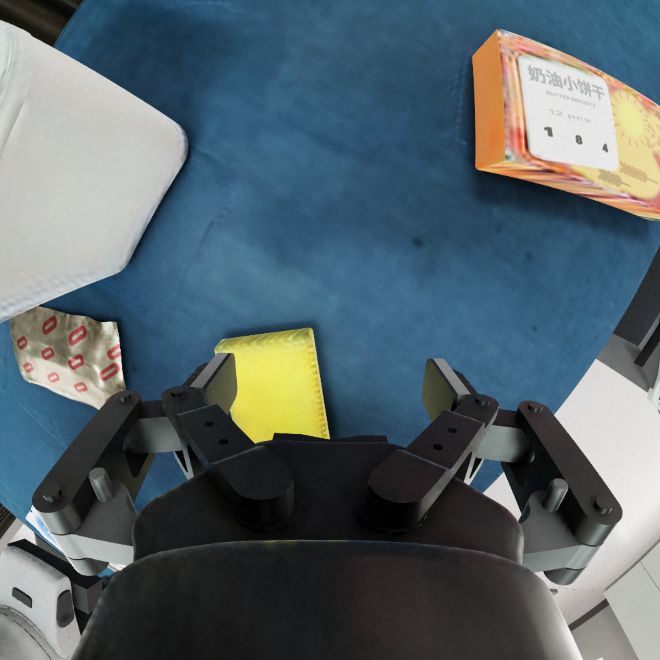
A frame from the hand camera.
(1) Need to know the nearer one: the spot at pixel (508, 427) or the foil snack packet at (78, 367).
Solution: The spot at pixel (508, 427).
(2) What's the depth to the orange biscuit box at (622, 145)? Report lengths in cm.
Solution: 15.1 centimetres.
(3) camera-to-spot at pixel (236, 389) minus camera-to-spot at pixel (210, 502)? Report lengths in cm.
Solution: 8.8 centimetres.
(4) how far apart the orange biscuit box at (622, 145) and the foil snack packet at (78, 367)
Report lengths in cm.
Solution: 46.4 centimetres.
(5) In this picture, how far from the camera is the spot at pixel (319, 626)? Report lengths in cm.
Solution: 1.9 centimetres.
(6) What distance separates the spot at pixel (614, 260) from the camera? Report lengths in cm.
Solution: 22.3 centimetres.
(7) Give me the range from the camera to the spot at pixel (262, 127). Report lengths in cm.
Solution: 20.2 centimetres.
